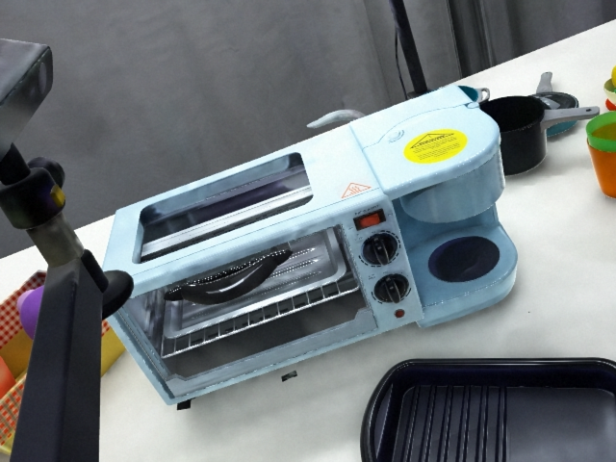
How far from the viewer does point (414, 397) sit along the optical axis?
628 millimetres

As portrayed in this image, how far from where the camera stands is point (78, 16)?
146.5 cm

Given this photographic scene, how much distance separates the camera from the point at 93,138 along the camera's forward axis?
1.65m

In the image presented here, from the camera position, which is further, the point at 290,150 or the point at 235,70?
the point at 235,70

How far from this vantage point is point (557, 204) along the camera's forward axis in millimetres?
813

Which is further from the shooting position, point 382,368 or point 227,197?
point 227,197

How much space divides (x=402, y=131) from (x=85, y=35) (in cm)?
111.8

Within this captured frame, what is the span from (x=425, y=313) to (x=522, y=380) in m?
0.13

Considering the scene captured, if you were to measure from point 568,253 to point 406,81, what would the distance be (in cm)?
103.4

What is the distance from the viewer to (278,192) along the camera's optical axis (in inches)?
29.91

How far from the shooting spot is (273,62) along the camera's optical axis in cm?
162.1

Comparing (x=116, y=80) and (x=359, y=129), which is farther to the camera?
(x=116, y=80)

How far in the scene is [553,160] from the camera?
0.90 m

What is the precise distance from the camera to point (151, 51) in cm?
155.1

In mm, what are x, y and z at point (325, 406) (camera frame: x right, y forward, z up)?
(20, 661, -194)

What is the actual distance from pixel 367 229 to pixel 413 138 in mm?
121

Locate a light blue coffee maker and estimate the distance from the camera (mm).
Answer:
(310, 218), 593 mm

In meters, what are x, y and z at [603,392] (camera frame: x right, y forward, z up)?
(0.279, 0.566, -0.152)
